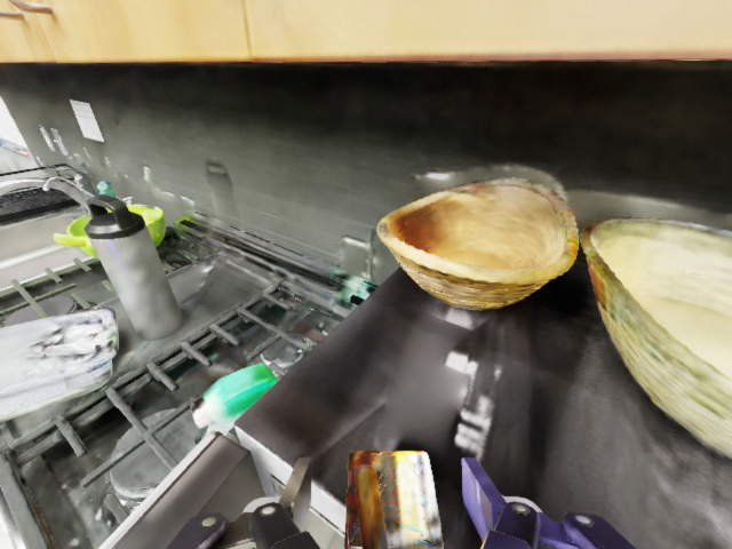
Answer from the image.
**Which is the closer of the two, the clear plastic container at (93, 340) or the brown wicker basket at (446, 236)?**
the brown wicker basket

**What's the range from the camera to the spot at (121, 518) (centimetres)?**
34.3 cm

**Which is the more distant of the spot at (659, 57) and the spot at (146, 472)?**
the spot at (146, 472)

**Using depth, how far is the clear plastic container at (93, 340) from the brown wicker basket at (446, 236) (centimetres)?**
52.0 cm

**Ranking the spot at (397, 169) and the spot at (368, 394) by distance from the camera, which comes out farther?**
the spot at (397, 169)

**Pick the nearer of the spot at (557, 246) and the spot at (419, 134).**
the spot at (557, 246)

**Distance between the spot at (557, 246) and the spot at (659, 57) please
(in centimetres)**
19.7 cm

